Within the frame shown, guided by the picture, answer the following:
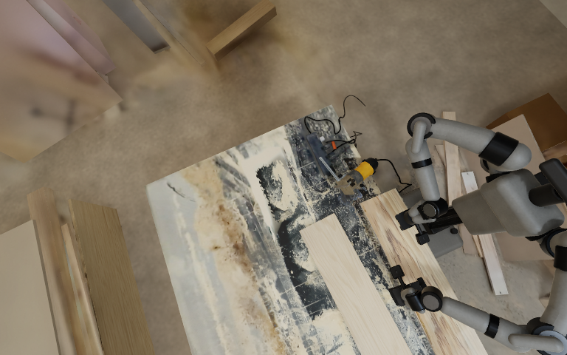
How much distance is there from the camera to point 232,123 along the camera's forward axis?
2535 millimetres

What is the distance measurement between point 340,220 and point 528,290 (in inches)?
65.13

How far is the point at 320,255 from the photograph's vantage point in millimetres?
1270

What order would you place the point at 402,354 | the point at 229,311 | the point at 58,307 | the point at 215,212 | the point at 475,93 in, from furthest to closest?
the point at 475,93, the point at 58,307, the point at 215,212, the point at 229,311, the point at 402,354

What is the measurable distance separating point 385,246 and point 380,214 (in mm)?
146

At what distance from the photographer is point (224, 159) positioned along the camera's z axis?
1.47 m

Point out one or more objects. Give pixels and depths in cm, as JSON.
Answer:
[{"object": "pale board", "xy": [379, 336], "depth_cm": 115.9}, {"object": "narrow pale slat", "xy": [488, 258], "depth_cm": 196.0}]

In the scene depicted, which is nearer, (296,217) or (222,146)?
(296,217)

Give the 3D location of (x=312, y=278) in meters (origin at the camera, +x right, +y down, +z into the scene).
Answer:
(0.132, 0.458, 1.264)

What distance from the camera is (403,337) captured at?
1162 mm

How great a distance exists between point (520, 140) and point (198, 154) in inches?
94.70

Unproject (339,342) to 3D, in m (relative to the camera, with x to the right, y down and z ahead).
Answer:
(0.240, 0.699, 1.185)

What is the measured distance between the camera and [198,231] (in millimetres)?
1383

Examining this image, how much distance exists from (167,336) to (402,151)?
2345mm

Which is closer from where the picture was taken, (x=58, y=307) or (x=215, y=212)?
(x=215, y=212)

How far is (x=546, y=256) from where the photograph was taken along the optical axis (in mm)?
1735

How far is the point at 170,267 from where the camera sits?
1.35 meters

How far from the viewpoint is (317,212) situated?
133.9 cm
